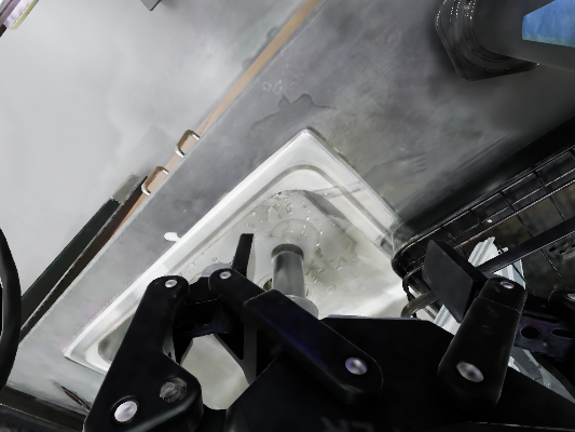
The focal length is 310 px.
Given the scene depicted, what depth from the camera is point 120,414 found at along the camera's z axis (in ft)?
0.20

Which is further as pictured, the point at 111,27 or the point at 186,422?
the point at 111,27

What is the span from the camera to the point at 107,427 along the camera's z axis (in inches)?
2.32

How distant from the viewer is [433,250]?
0.15m

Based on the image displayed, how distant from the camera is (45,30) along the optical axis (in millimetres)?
966

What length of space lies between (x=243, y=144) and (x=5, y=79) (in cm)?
127.6

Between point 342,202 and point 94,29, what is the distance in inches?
43.30

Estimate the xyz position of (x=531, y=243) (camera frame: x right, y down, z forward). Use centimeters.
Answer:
(16.5, 1.9, 22.4)

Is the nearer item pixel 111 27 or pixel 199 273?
pixel 199 273

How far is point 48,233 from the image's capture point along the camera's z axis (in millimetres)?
1426

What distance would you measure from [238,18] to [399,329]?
3.644 ft

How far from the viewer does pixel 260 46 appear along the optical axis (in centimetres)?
102.0

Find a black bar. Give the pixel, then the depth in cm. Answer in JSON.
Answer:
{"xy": [71, 250], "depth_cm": 81.5}

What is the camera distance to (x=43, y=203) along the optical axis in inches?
52.42

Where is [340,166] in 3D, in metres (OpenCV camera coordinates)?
(0.052, -0.049, 0.316)

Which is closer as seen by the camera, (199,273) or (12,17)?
(12,17)

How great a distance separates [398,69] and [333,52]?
0.189ft

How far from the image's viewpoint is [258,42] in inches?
39.87
